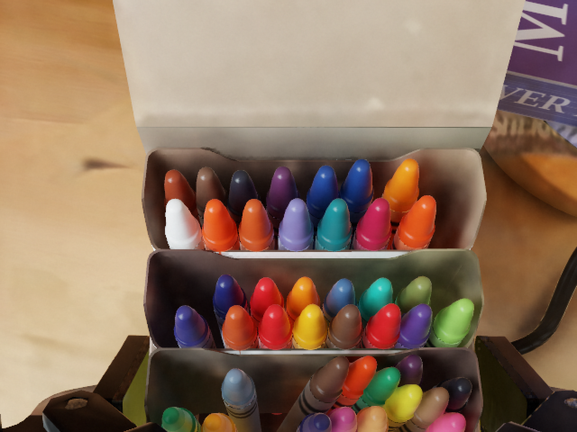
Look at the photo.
Estimate how far from the lens point (103, 390) is. Tell me briefly.
From where the picture was taken, point (103, 390) is about 14.5 cm away.
Point (394, 41) or point (196, 236), which one's closer? Tell me briefly.
Between point (394, 41) and point (196, 236), the nearer to the camera turns out to be point (394, 41).
Work out how far point (407, 13) is from the camera's viewpoint. Tell me briefly.
Point (407, 13) appears at a camera distance of 12.4 cm.
Of the two, point (442, 337) and point (117, 422), which is closest to the camera? Tell me briefly.
Of point (442, 337) and point (117, 422), the one in front from the camera's view is point (117, 422).
Report the depth value at point (401, 76). Tell me briefly.
The z-distance from the camera to point (401, 76) is 13.4 cm.
distance point (103, 390) and point (196, 236)
Tell me briefly.
The distance of point (103, 390) from point (196, 236) is about 3.8 cm.
